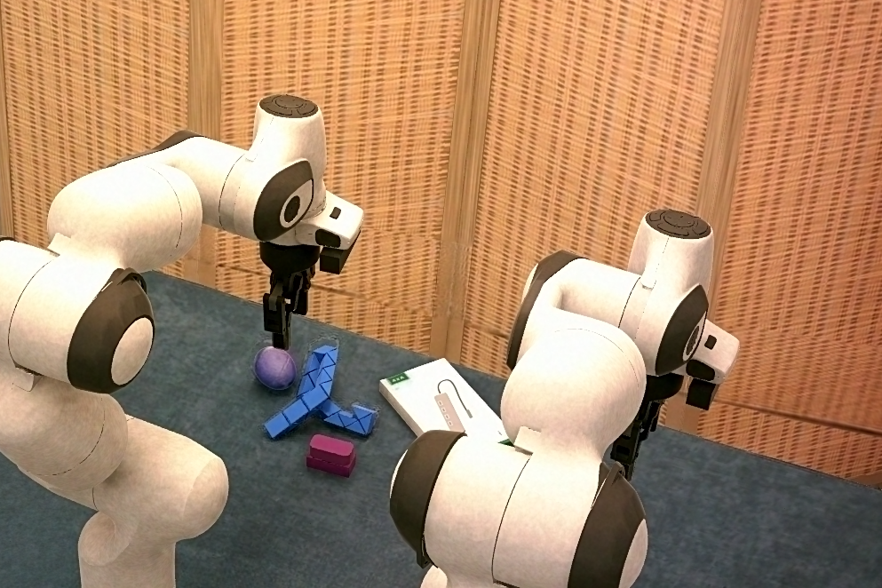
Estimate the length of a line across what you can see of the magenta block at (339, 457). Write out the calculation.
Physical span ≈ 6.8 cm
Endpoints: (310, 449), (356, 462)
Apparent span = √((356 - 310)² + (462 - 449)²) = 48 px
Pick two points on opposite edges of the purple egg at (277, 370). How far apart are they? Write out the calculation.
Physical span ≈ 6.9 cm
Endpoints: (258, 351), (291, 384)
Apparent span = √((291 - 258)² + (384 - 351)²) = 47 px
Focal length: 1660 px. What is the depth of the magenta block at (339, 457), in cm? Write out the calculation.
Distance = focal length · physical span / apparent span = 1660 · 6.8 / 48 = 235.2 cm
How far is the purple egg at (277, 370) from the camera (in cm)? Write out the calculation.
Distance = focal length · physical span / apparent span = 1660 · 6.9 / 47 = 243.7 cm
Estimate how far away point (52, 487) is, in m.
1.759
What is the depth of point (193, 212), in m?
1.674
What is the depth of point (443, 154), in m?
3.089
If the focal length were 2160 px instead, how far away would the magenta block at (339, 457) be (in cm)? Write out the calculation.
Distance = focal length · physical span / apparent span = 2160 · 6.8 / 48 = 306.0 cm
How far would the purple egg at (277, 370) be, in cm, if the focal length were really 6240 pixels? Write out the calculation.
Distance = focal length · physical span / apparent span = 6240 · 6.9 / 47 = 916.1 cm
